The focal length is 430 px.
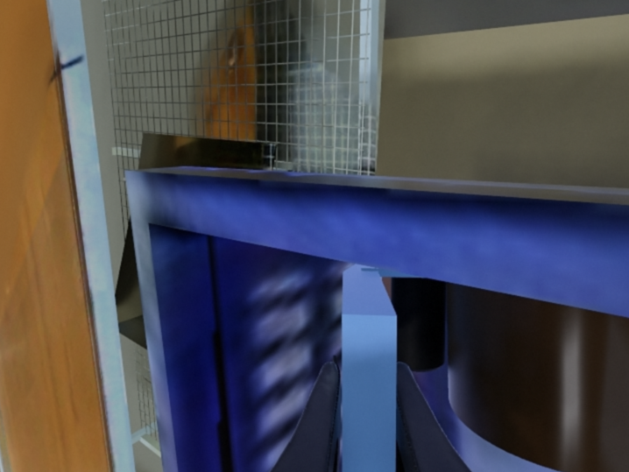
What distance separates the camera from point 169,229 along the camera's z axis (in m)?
0.13

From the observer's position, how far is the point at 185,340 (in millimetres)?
142

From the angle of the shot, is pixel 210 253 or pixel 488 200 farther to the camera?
pixel 210 253

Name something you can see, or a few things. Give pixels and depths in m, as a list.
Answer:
- light blue holder (412, 324): 0.179 m

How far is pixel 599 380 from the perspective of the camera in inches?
4.17

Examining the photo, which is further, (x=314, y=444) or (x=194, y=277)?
(x=194, y=277)

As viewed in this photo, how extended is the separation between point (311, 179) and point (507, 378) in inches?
3.25

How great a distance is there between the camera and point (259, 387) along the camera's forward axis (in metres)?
0.17

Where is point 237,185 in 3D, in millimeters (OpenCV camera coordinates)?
(-17, -12, 100)

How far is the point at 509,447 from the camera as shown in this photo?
122 millimetres

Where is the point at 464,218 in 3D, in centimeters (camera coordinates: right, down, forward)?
(2.4, -0.3, 6.6)

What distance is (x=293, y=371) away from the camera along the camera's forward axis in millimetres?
179

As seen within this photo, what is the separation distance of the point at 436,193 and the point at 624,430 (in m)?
0.09

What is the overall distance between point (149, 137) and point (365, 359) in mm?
1074

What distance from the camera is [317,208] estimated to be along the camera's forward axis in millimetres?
86

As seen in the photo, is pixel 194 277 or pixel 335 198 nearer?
pixel 335 198

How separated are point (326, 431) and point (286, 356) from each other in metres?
0.09

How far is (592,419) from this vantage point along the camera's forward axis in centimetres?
10.7
